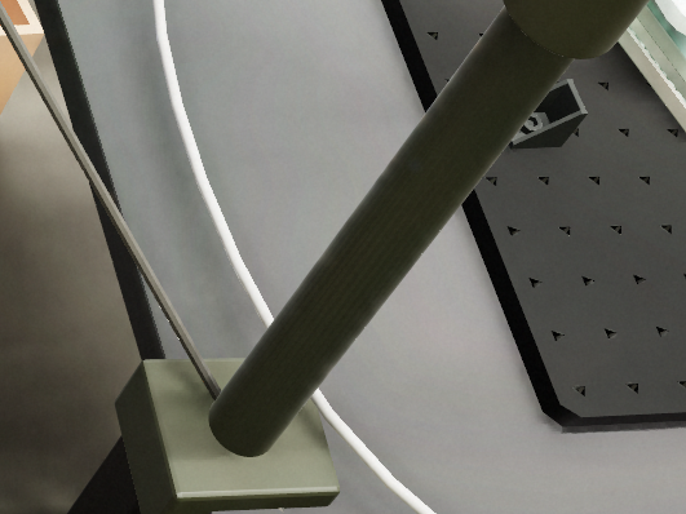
From the viewpoint of this photo, the spot at pixel (486,499) is 110.2 cm away.
The spot at pixel (527,239) lies at roughly 117.2 cm from the camera.
The camera sees the spot at pixel (432,78) at a depth of 120.2 cm.
From the lens, the spot at pixel (579,193) is about 120.0 cm away.
The spot at pixel (175,12) sits 118.0 cm from the camera.
